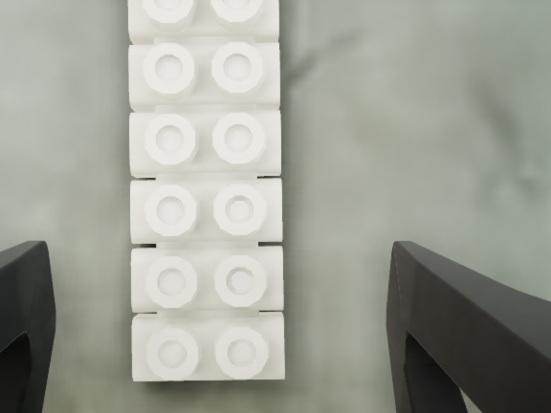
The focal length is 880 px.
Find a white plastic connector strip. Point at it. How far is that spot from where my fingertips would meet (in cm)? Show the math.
Where the fingertips would meet: pixel (220, 279), depth ≈ 12.6 cm
White plastic connector strip: pixel (210, 130), depth ≈ 13.7 cm
Forward = object depth − fingertip depth = 13.7 − 12.6 = 1.1 cm
Right of the fingertips ≈ -0.2 cm
Down from the fingertips ≈ -2.2 cm
Straight-line distance = √(forward² + right² + down²) = √(1.1² + (-0.2)² + (-2.2)²) = 2.5 cm
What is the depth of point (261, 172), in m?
0.139
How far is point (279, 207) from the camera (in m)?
0.137
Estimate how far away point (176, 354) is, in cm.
13.3
